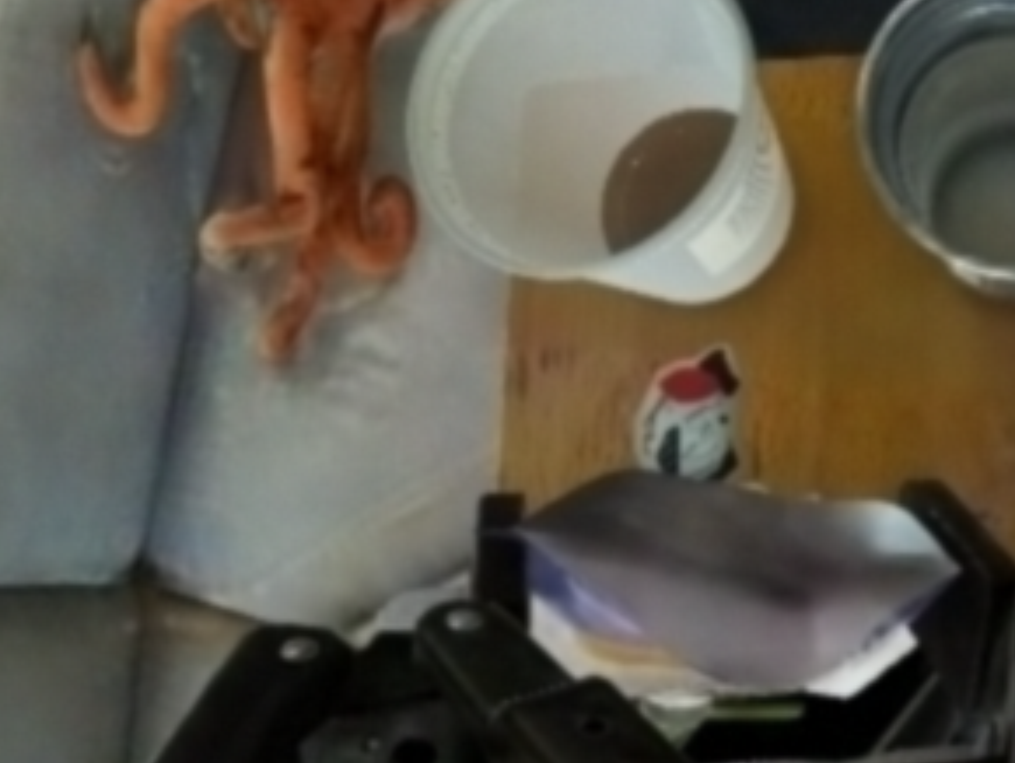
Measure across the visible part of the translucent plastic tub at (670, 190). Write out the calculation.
Actual size ≈ 12.3 cm
Edge pixels: (413, 73), (776, 135)
Size in the image = √((776 − 413)² + (135 − 73)²) = 368 px
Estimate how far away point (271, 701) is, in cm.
10.4
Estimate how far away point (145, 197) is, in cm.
116.2
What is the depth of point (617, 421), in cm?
45.4
